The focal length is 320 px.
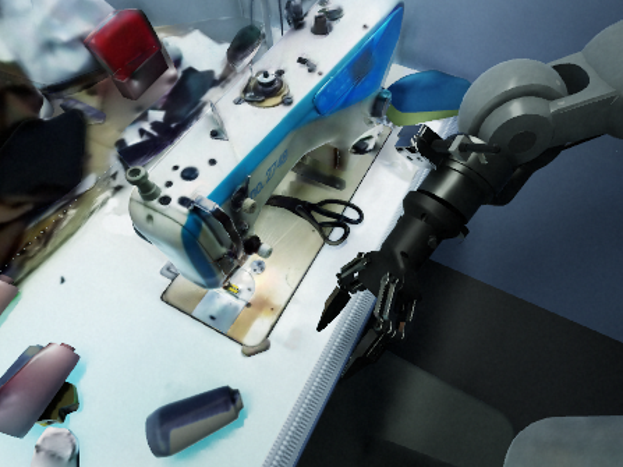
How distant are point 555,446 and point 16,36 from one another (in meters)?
1.03

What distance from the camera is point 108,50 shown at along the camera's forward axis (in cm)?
73.1

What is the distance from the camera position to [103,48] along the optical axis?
72.3 cm

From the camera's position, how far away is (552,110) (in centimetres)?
27.2

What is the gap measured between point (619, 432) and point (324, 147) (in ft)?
1.76

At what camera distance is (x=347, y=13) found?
1.564 feet

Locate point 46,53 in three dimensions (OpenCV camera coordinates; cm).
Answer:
(-54.6, -36.3, 73.9)

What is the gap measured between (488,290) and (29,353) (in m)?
1.39

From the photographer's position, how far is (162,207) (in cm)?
31.5

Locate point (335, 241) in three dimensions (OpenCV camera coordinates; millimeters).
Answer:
(45, 22, 535)

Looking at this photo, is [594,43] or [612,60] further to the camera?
[594,43]

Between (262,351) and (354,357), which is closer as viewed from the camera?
(354,357)

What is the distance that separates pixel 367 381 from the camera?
0.87 m

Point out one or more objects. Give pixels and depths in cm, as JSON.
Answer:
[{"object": "crumpled bag", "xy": [39, 42], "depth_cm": 73.3}, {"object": "tapered cylinder", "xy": [202, 421], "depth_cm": 36.9}, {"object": "red box", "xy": [121, 46], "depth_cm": 74.8}]

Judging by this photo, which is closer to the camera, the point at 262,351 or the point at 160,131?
the point at 262,351

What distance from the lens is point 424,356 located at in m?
1.13

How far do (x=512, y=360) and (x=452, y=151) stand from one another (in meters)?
1.20

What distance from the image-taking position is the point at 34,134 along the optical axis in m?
0.67
